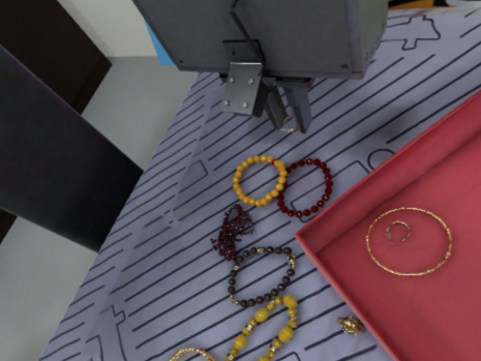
**Question:** Looking at the picture, what's the actual width of the dark brown bead bracelet at pixel (291, 258)?
1. 28 mm
2. 57 mm
3. 243 mm
4. 118 mm
**Answer:** 2

**Question:** Calculate the distance from the yellow bead bracelet at pixel (280, 170) to the red bead bracelet at pixel (324, 164).
1. 43 mm
2. 62 mm
3. 30 mm
4. 21 mm
**Answer:** 1

